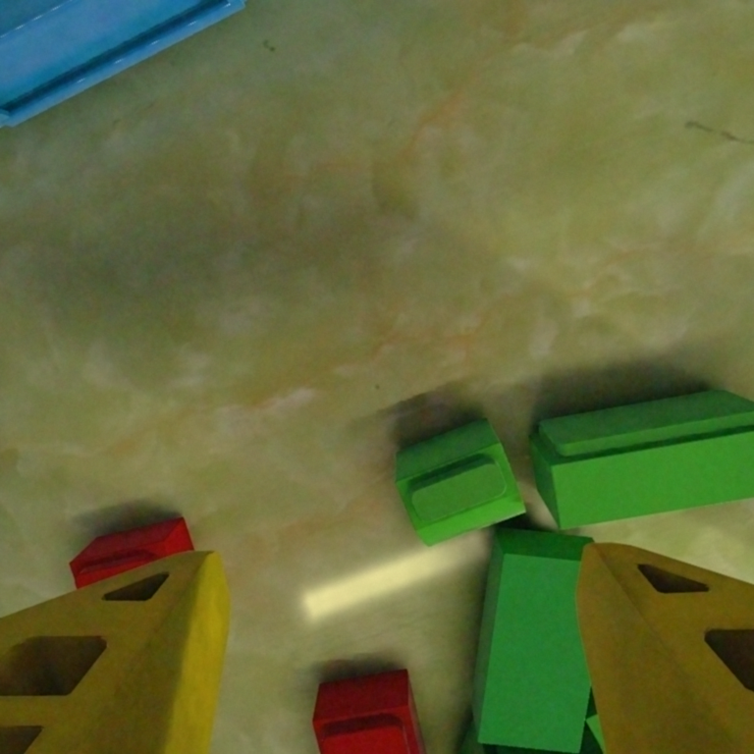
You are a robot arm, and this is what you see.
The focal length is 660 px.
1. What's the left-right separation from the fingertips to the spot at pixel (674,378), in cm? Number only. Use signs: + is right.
+8.8
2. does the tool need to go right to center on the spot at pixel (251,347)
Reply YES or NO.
NO
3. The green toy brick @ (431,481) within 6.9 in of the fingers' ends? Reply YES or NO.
YES
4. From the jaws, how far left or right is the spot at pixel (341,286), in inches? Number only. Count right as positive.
-0.7
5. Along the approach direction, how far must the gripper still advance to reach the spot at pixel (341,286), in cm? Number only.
12.4
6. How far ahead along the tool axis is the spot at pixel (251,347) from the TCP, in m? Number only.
0.117
